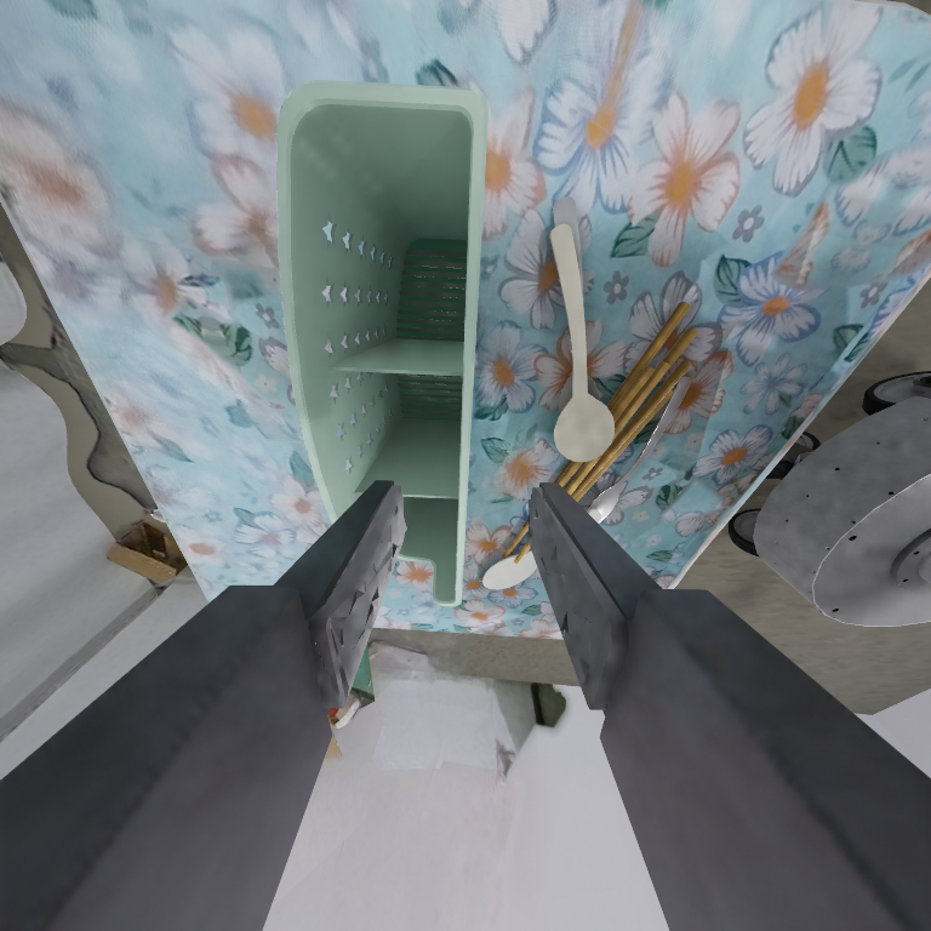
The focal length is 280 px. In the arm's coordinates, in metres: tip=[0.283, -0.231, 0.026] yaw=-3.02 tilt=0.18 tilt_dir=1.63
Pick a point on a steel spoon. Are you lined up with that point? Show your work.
Steel spoon: at (605, 503)
Spot straight below the gripper: (467, 437)
Error right in the image: about 0.154 m
Error up in the image: about -0.143 m
Image right, in the arm's axes = (cos(yaw), sin(yaw)) = (cos(-3.02), sin(-3.02)) = (-0.993, -0.121)
Image up, in the arm's axes = (-sin(yaw), cos(yaw)) = (0.121, -0.993)
Move = error right * image right + error up * image up = 0.154 * (-0.993, -0.121) + (-0.143) * (0.121, -0.993) = (-0.170, 0.123) m
Goal = tip + move = (0.283, -0.231) + (-0.170, 0.123) = (0.113, -0.108) m
Length of the move = sqrt((-0.170)^2 + 0.123^2) = 0.210 m
Lined up (within 0.02 m)? 0.210 >= 0.02, so no
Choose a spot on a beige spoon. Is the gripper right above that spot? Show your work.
Beige spoon: at (594, 420)
Spot straight below the gripper: (467, 437)
Error right in the image: about 0.110 m
Error up in the image: about -0.040 m (measured parallel to the ground, though from here the point appears above the landing spot)
Image right, in the arm's axes = (cos(yaw), sin(yaw)) = (cos(-3.02), sin(-3.02)) = (-0.993, -0.121)
Image up, in the arm's axes = (-sin(yaw), cos(yaw)) = (0.121, -0.993)
Move = error right * image right + error up * image up = 0.110 * (-0.993, -0.121) + (-0.040) * (0.121, -0.993) = (-0.114, 0.026) m
Goal = tip + move = (0.283, -0.231) + (-0.114, 0.026) = (0.169, -0.205) m
Length of the move = sqrt((-0.114)^2 + 0.026^2) = 0.117 m
Lined up (within 0.02 m)? 0.117 >= 0.02, so no
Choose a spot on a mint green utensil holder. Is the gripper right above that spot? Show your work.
Mint green utensil holder: at (375, 154)
Spot straight below the gripper: (467, 437)
Error right in the image: about -0.032 m
Error up in the image: about 0.085 m
Image right, in the arm's axes = (cos(yaw), sin(yaw)) = (cos(-3.02), sin(-3.02)) = (-0.993, -0.121)
Image up, in the arm's axes = (-sin(yaw), cos(yaw)) = (0.121, -0.993)
Move = error right * image right + error up * image up = -0.032 * (-0.993, -0.121) + 0.085 * (0.121, -0.993) = (0.042, -0.081) m
Goal = tip + move = (0.283, -0.231) + (0.042, -0.081) = (0.325, -0.312) m
Length of the move = sqrt(0.042^2 + (-0.081)^2) = 0.091 m
Lined up (within 0.02 m)? 0.091 >= 0.02, so no
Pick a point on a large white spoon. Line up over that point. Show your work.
Large white spoon: at (493, 578)
Spot straight below the gripper: (467, 437)
Error right in the image: about 0.039 m
Error up in the image: about -0.261 m
Image right, in the arm's axes = (cos(yaw), sin(yaw)) = (cos(-3.02), sin(-3.02)) = (-0.993, -0.121)
Image up, in the arm's axes = (-sin(yaw), cos(yaw)) = (0.121, -0.993)
Move = error right * image right + error up * image up = 0.039 * (-0.993, -0.121) + (-0.261) * (0.121, -0.993) = (-0.070, 0.254) m
Goal = tip + move = (0.283, -0.231) + (-0.070, 0.254) = (0.213, 0.023) m
Length of the move = sqrt((-0.070)^2 + 0.254^2) = 0.263 m
Already lined up (within 0.02 m)? 0.263 >= 0.02, so no
